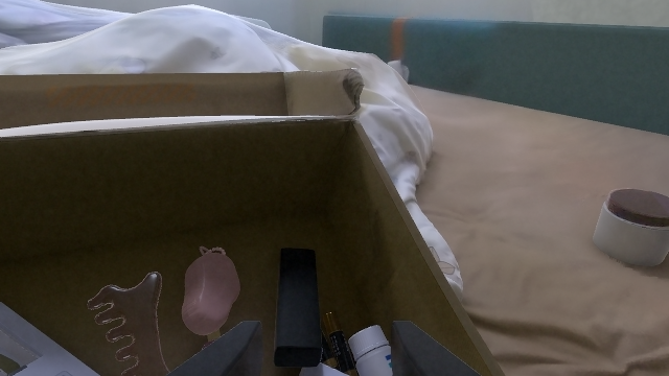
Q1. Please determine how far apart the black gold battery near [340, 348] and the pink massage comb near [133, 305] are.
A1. 134 mm

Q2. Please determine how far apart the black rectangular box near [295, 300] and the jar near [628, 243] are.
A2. 367 mm

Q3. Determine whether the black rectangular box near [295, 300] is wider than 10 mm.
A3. yes

